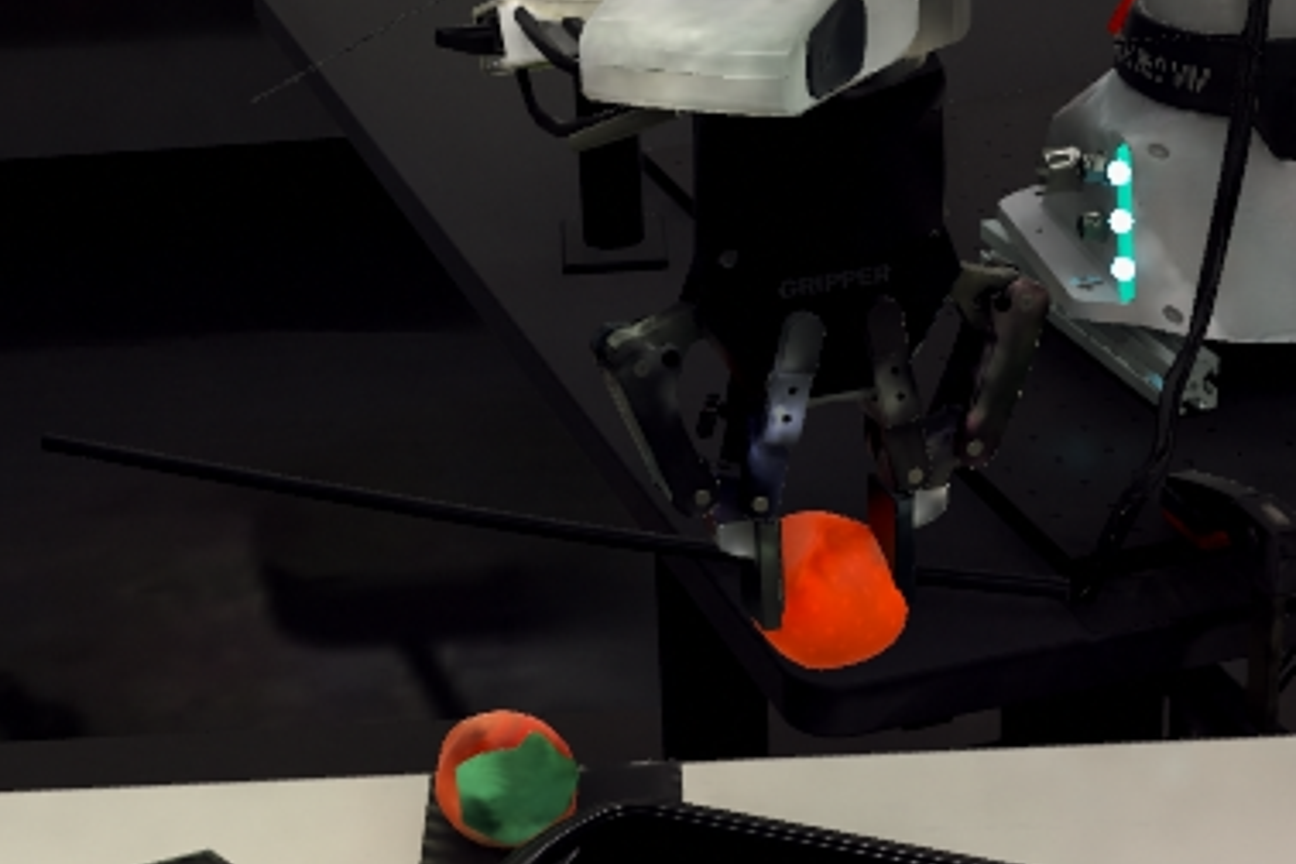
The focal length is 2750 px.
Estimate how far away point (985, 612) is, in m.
1.16
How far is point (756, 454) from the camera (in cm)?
81.7
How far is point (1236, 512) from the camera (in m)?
1.12
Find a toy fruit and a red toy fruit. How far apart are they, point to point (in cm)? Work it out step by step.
Toy fruit: at (498, 793), depth: about 102.4 cm
Red toy fruit: at (834, 608), depth: about 83.8 cm
Difference across the image: about 12.4 cm
Depth difference = 102.4 - 83.8 = 18.6 cm
Straight-line distance = sqrt(difference across the image^2 + depth difference^2) = sqrt(12.4^2 + 18.6^2) = 22.4 cm
